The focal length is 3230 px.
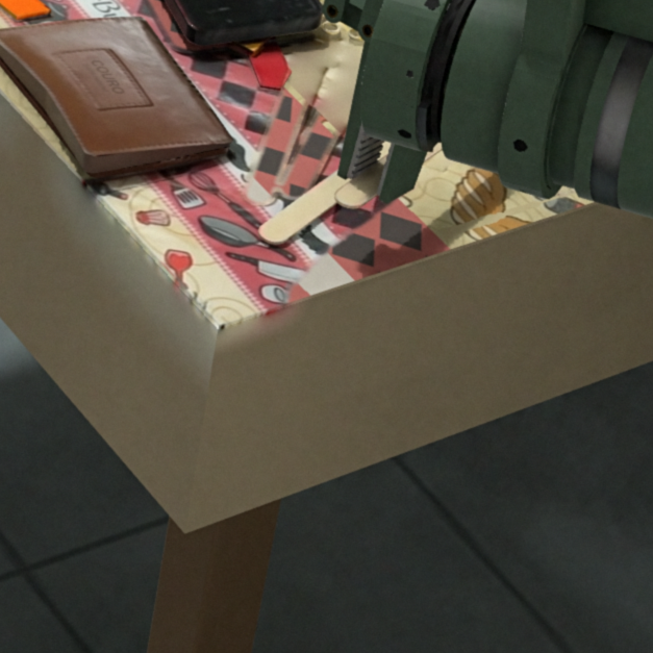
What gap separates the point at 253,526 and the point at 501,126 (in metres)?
0.680

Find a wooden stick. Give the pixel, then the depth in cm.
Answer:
(366, 191), 147.9 cm

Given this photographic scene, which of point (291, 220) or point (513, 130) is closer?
point (513, 130)

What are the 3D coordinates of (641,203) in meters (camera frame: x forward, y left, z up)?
(1.133, -0.110, 0.043)

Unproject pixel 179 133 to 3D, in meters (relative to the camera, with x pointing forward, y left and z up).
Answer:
(1.534, 0.070, 0.091)

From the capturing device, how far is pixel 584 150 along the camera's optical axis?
3.691ft

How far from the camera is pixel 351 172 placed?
148.2cm

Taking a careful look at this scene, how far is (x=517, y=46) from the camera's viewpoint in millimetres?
1128

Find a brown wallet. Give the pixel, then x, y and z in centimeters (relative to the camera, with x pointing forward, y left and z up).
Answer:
(77, 90), at (154.0, 11.8, 11.2)

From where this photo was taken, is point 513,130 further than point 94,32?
No

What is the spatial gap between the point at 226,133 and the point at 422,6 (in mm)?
416

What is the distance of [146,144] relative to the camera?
59.85 inches

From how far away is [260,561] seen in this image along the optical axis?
1.802 m

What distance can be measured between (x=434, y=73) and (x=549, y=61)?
0.047 metres

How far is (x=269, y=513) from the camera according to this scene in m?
1.778

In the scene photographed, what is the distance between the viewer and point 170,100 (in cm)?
155.5

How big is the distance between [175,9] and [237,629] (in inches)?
15.57

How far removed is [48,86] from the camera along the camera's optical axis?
153.7cm
